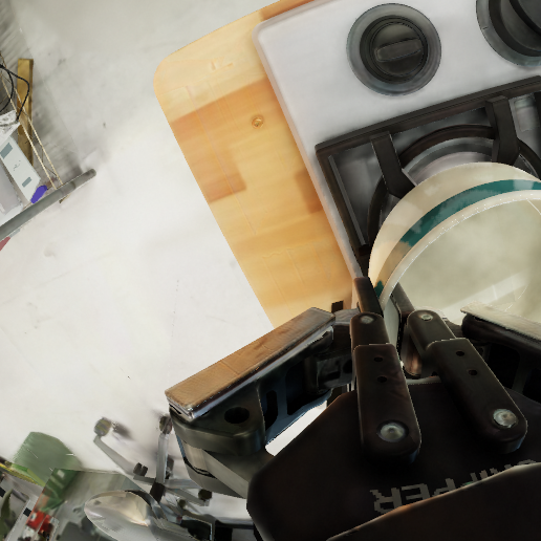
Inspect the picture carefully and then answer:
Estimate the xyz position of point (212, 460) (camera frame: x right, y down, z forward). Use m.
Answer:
(-0.015, 0.046, 0.085)

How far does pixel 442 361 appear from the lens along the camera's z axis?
0.093 metres

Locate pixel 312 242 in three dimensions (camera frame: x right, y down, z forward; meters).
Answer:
(0.028, -0.018, 0.253)

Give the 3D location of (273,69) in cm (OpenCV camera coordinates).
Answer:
(0.0, -10.7, 18.6)

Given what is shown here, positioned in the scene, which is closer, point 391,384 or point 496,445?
point 496,445

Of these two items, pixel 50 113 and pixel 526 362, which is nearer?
pixel 526 362

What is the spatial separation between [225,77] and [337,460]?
0.679 ft

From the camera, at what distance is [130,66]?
2.441 feet

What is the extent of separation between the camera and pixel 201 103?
0.713ft

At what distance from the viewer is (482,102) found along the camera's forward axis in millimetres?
162

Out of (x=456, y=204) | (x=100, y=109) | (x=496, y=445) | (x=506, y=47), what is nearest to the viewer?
(x=496, y=445)

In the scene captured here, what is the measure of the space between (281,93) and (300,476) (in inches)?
7.26

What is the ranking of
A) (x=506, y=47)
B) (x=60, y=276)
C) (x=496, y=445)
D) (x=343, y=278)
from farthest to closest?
(x=60, y=276) → (x=343, y=278) → (x=506, y=47) → (x=496, y=445)

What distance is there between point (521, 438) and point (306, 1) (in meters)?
0.218

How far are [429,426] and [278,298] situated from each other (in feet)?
0.680

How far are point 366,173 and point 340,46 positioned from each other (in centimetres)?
7.3

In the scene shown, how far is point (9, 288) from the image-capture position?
122.9cm

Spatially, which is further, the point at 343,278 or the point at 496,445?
the point at 343,278

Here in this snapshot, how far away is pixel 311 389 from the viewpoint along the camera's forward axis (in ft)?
0.400

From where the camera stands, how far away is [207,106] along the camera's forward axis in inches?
8.58

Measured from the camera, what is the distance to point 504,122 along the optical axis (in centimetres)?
15.7

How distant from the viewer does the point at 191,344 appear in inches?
45.45

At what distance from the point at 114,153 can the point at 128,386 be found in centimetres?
88.4
